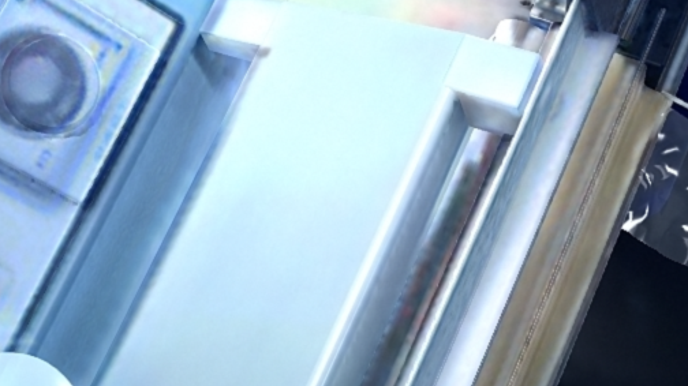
(1) Judge whether the surface at column 17, row 66 lies more than 64 centimetres away from the camera.
Solution: no
(2) Could you estimate how far the surface at column 238, row 248 is from the camera in cm? Reply in plain English.
Solution: It's about 30.5 centimetres away.
(3) Depth of the surface at column 396, row 86 from the viewer in cm? Reply in plain English.
Solution: Looks like 30.6 centimetres.
(4) Taking the surface at column 247, row 119 as the closer one, how much farther is the surface at column 437, row 11 in cm? Reply in plain English.
Solution: 8.5 centimetres more distance.
(5) 20 centimetres: is the surface at column 325, row 205 farther than that from the camera?
Solution: yes
(6) Compute the depth of the surface at column 251, row 194 in camera coordinates. [cm] Reply in plain English.
Solution: 31.1 centimetres.
(7) How far do you reckon the surface at column 247, row 119 is from the surface at column 437, row 11 in cm? Reply in plain English.
Solution: I'd say 11.5 centimetres.
